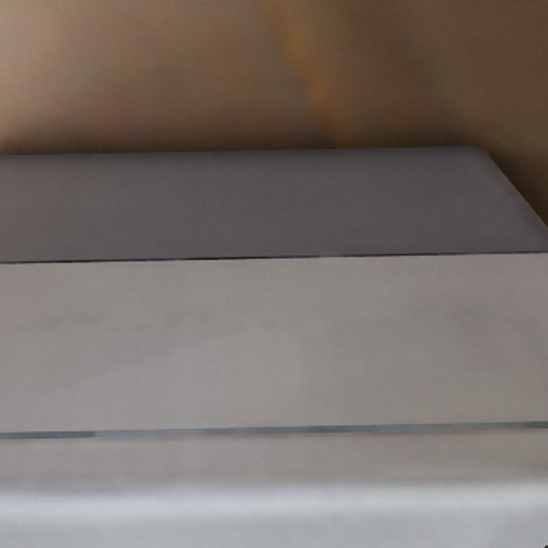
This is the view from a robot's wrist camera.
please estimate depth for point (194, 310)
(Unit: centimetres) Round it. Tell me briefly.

10 cm or so.

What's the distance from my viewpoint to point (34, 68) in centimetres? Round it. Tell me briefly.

Around 14 cm.

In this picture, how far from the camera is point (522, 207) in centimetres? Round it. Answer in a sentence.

It's about 12 cm away.

